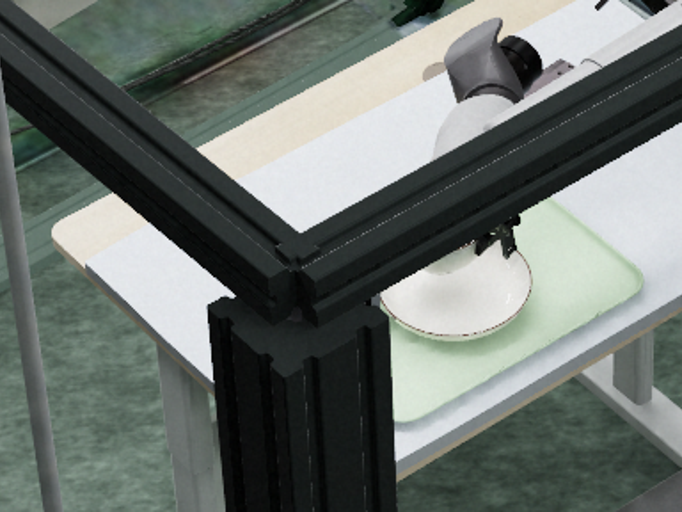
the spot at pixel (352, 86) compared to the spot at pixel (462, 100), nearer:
the spot at pixel (462, 100)
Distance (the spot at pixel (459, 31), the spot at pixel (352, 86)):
0.17 meters
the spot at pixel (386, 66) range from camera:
4.26 meters
